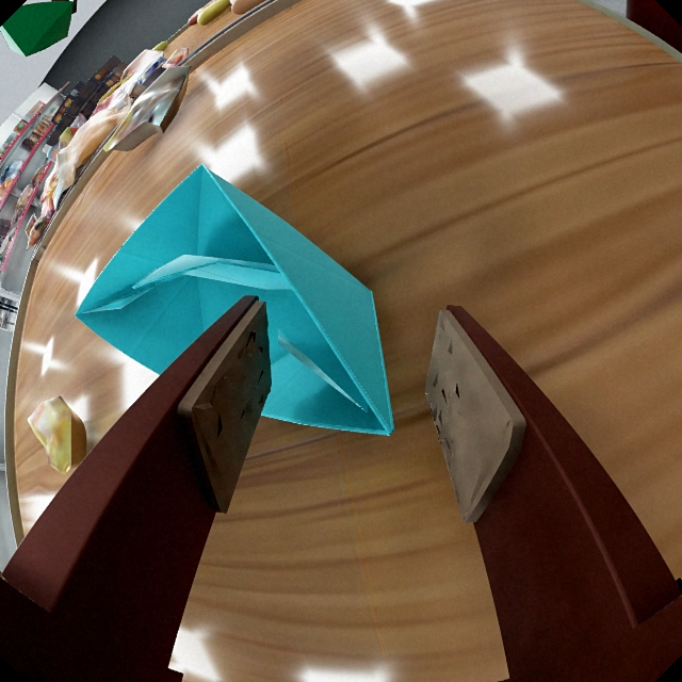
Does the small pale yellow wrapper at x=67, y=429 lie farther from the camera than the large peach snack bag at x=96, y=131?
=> No
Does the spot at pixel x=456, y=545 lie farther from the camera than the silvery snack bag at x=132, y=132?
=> No
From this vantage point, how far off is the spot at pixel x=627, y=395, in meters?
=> 0.074
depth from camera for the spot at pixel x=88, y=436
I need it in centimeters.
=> 20.5
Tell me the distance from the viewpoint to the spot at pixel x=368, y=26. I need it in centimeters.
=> 18.6
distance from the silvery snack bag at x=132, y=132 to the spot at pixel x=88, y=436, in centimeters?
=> 34.5
